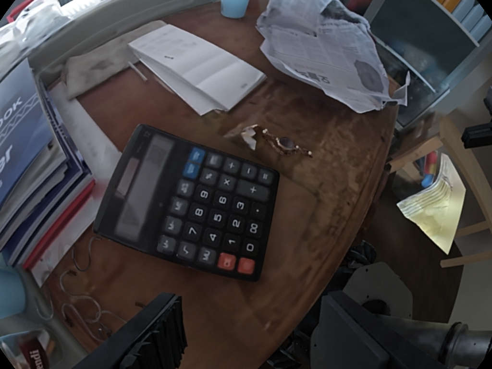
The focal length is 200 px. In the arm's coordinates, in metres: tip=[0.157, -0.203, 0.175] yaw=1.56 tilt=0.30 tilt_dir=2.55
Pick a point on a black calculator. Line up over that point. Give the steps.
Black calculator: at (187, 202)
Spot straight below the gripper: (228, 288)
Error right in the picture ≈ -0.041 m
Error up in the picture ≈ 0.082 m
Picture right, in the arm's axes = (cos(yaw), sin(yaw)) = (cos(1.56), sin(1.56)) = (0.011, 1.000)
Picture up, in the arm's axes = (-sin(yaw), cos(yaw)) = (-1.000, 0.011)
Move = error right × picture right + error up × picture up = -0.041 × (0.011, 1.000) + 0.082 × (-1.000, 0.011) = (-0.082, -0.040) m
New position = tip + move = (0.157, -0.203) + (-0.082, -0.040) = (0.075, -0.243) m
Length of the move = √((-0.082)² + (-0.040)²) = 0.091 m
Lined up already (within 0.02 m)? 0.091 ≥ 0.02, so no
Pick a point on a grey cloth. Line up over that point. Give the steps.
Grey cloth: at (97, 67)
Spot straight below the gripper: (228, 288)
Error right in the picture ≈ -0.238 m
Error up in the picture ≈ 0.299 m
Picture right, in the arm's axes = (cos(yaw), sin(yaw)) = (cos(1.56), sin(1.56)) = (0.011, 1.000)
Picture up, in the arm's axes = (-sin(yaw), cos(yaw)) = (-1.000, 0.011)
Move = error right × picture right + error up × picture up = -0.238 × (0.011, 1.000) + 0.299 × (-1.000, 0.011) = (-0.302, -0.235) m
New position = tip + move = (0.157, -0.203) + (-0.302, -0.235) = (-0.145, -0.438) m
Length of the move = √((-0.302)² + (-0.235)²) = 0.383 m
Lined up already (within 0.02 m)? 0.383 ≥ 0.02, so no
